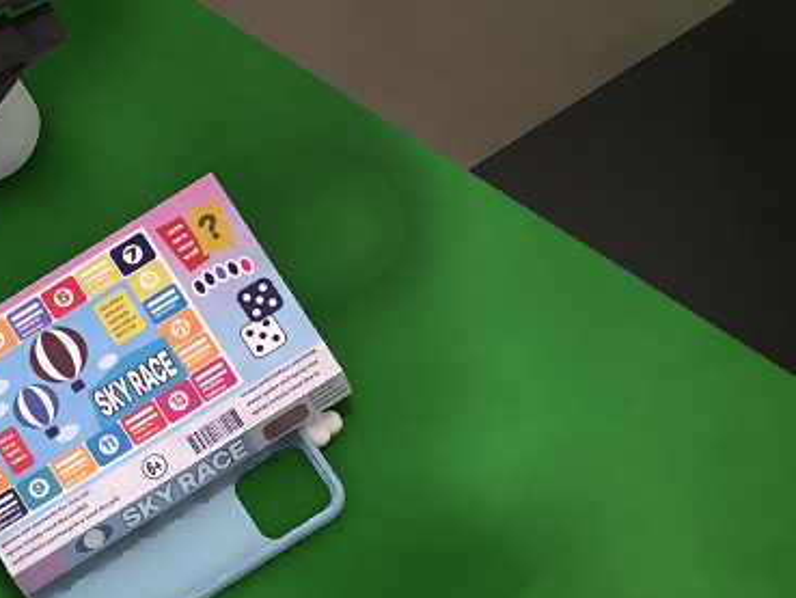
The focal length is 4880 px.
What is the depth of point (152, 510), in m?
2.235
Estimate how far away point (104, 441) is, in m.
2.229
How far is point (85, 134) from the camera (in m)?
2.339
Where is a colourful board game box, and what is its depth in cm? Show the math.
Position in the image: (55, 450)
Opposite edges: (51, 272), (190, 494)
Size in the image = √((190 - 51)² + (494 - 272)²) = 262 px
Physical size ≈ 12.4 cm
Distance from the camera = focal length · physical size / size in the image = 4880 · 12.4 / 262 = 231.0 cm
